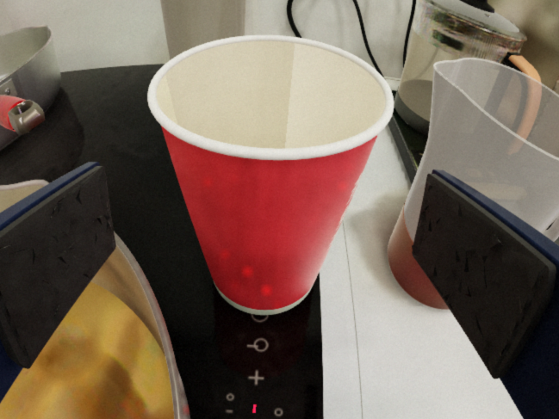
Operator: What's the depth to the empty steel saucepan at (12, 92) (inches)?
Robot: approx. 9.9 in
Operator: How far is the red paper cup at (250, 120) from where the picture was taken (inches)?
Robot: approx. 6.9 in
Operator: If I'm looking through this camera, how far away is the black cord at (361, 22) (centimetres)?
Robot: approx. 49.3 cm
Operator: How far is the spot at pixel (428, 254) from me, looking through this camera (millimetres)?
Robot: approx. 85 mm
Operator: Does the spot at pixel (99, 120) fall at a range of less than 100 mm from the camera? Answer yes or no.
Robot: no
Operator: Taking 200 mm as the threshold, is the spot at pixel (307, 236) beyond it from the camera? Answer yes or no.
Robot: no
